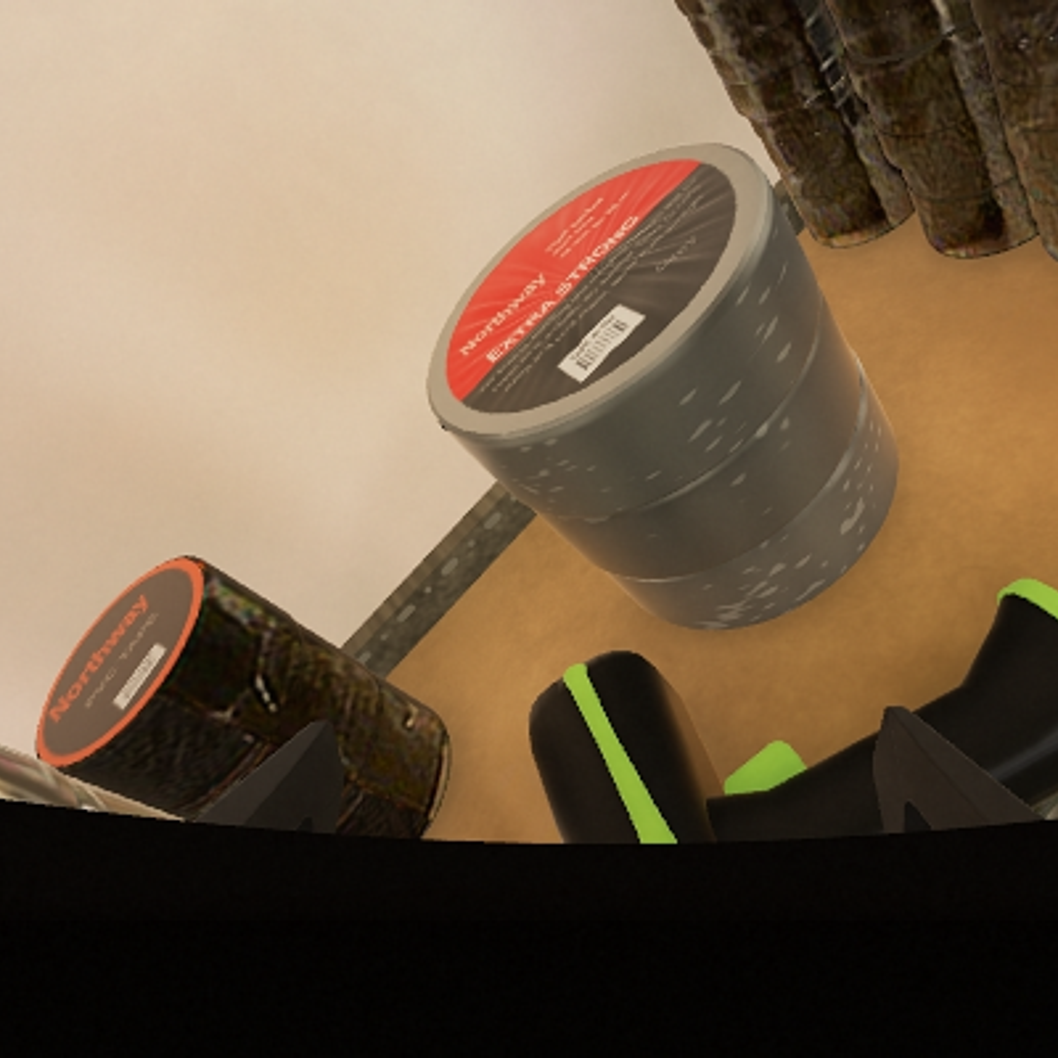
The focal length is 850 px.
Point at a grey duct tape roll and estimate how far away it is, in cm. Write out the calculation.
Position in the image: (646, 350)
Opposite edges: (493, 475), (774, 194)
Apparent size = √((774 − 493)² + (475 − 194)²) = 397 px
Actual size ≈ 13.5 cm
Depth = focal length × actual size ÷ apparent size = 850 × 13.5 ÷ 397 = 28.9 cm
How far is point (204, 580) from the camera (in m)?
0.340
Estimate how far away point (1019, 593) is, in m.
0.263
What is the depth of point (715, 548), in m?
0.325
